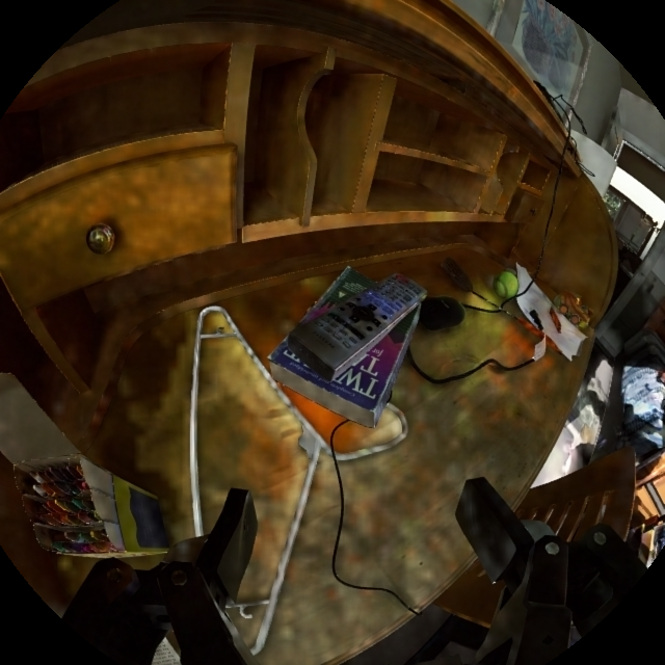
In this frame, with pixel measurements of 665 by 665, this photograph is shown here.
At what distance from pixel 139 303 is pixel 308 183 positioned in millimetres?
293

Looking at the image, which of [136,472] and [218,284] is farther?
[218,284]

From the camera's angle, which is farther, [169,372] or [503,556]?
[169,372]

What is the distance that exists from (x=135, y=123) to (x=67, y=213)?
0.568 feet

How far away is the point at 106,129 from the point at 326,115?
25.6cm

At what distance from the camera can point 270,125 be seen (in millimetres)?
234

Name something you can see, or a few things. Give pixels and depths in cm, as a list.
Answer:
- spatula [459, 276]: 52.7 cm
- black computer mouse [448, 312]: 40.5 cm
- white hanger [310, 433]: 26.2 cm

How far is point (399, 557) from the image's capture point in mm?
187

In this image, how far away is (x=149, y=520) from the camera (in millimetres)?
148

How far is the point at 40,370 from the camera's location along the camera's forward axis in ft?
0.69

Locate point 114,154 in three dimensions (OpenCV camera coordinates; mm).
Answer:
(-148, -121, 114)

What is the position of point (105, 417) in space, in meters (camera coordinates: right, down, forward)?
(-0.259, 0.097, 0.223)

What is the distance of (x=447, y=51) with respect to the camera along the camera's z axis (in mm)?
118

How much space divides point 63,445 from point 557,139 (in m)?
0.70

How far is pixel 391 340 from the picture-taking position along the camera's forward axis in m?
0.27

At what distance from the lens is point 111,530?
0.09m

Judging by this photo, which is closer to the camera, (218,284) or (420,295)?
(420,295)

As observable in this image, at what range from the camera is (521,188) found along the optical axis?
1.362 feet
